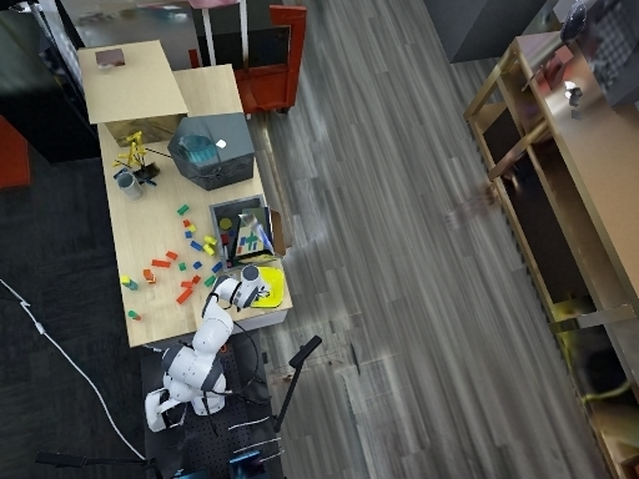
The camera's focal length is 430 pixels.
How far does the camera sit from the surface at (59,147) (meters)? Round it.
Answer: 3.1 m
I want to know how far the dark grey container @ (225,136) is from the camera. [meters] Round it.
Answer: 2.2 m
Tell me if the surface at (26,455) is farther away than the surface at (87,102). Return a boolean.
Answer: True
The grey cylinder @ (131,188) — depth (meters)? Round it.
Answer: 2.2 m
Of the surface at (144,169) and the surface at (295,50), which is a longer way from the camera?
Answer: The surface at (295,50)
